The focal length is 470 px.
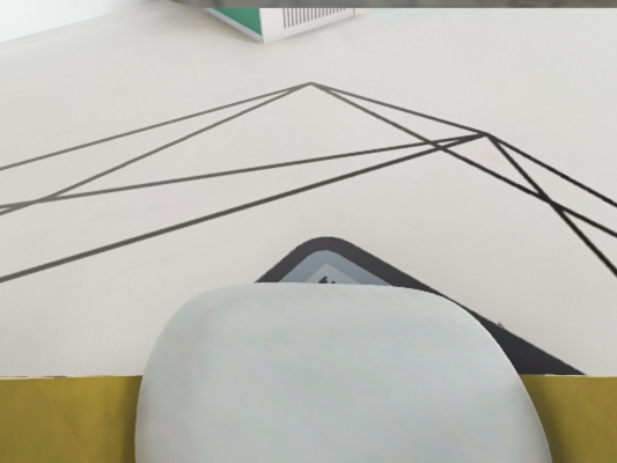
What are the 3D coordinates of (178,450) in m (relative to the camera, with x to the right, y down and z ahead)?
(-0.019, 0.033, 0.072)

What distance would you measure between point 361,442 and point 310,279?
69mm

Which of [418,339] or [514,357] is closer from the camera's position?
[418,339]

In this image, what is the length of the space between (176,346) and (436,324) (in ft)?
0.157

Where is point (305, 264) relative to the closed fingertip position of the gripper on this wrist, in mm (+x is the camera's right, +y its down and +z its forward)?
(-6, -26, 46)

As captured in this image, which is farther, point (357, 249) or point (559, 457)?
point (357, 249)

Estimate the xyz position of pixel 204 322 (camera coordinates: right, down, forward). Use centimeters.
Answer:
(-1.9, 1.7, 9.0)

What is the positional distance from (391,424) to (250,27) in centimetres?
34.7

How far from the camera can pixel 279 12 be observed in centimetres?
35.0

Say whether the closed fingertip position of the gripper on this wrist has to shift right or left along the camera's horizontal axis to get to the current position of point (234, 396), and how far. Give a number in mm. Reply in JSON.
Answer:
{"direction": "left", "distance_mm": 17}

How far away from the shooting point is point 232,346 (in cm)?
8.5

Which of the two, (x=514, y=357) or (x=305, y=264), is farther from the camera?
(x=305, y=264)

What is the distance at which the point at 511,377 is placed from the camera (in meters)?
0.081

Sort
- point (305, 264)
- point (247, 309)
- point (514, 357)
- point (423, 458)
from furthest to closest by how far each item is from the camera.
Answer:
point (305, 264) → point (514, 357) → point (247, 309) → point (423, 458)

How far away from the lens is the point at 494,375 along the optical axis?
0.080 metres

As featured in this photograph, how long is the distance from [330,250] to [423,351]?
2.55 inches

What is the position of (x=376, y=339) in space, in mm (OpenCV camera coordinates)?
(12, 20, 86)

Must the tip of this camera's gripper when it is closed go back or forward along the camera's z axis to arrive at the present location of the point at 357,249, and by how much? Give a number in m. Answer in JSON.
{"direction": "forward", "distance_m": 0.050}

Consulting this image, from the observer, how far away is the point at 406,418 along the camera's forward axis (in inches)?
2.93

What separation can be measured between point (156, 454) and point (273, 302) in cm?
3.3

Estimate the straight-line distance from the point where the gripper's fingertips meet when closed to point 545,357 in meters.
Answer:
0.058

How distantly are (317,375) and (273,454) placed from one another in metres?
0.015

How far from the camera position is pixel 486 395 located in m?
0.077

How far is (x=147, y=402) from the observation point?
79 mm

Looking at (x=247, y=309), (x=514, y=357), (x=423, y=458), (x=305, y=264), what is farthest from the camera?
(x=305, y=264)

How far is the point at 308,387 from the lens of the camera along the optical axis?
0.259 feet

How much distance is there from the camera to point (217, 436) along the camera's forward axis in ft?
0.239
